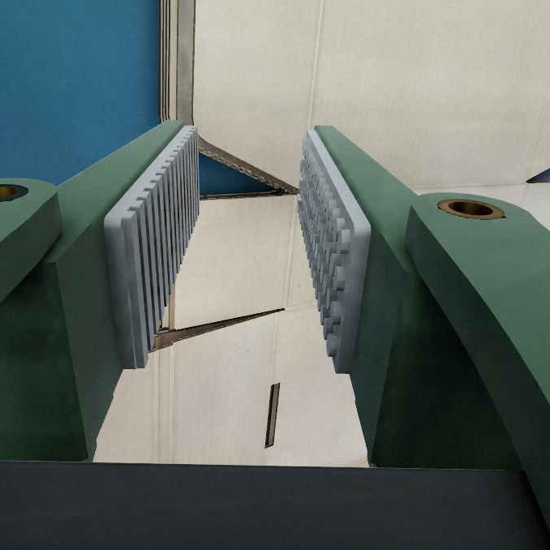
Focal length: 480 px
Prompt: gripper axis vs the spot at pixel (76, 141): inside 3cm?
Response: No.

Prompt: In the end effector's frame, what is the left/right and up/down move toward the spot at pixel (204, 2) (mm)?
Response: 14mm to the left, 40mm up.

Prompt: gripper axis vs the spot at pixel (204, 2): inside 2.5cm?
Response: No.

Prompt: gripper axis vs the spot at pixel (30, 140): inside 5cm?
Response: No.

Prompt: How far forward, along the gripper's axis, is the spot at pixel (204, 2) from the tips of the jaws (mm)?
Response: About 48mm.

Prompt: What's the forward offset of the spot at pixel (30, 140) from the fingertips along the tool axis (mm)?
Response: About 36mm.

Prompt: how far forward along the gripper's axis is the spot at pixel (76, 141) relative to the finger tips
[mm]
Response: About 44mm.

